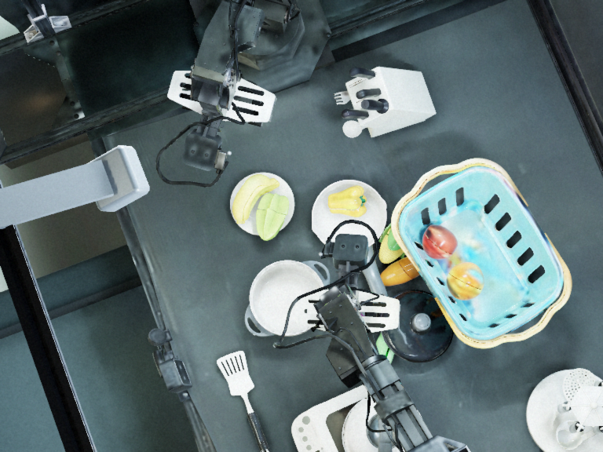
distance from the yellow toy fruit at [260, 187] to the teal basket at [510, 280]?
=> About 1.4 ft, straight-line.
Does the yellow toy fruit at [260, 187] fall at a range of less than 5 ft from the camera? Write 1 for yes and 0 for no.
=> 0
How far does the teal basket at [510, 280] lie from the point of view of this shot?
=> 8.2 ft from the camera.
camera to the spot at [143, 284] distance pls
=> The spot at [143, 284] sits about 8.3 ft away.
Distance from the green toy at [268, 226] to the spot at [140, 419]?
=> Best guess: 1.5 ft.
How much distance lies between the spot at [94, 314] and the spot at [303, 312], point to point?
=> They're about 1.8 ft apart.
Tell me the distance from the camera to the green toy at [268, 226].
=> Around 8.2 ft.
